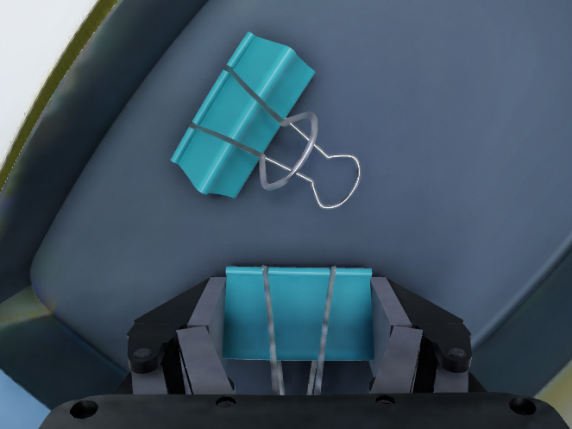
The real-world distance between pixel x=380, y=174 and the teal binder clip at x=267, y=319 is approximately 2.5 inches.
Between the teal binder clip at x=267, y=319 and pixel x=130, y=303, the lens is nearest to the teal binder clip at x=267, y=319.
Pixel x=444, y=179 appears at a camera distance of 5.7 inches.
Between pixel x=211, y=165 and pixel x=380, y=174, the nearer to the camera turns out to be pixel x=211, y=165.
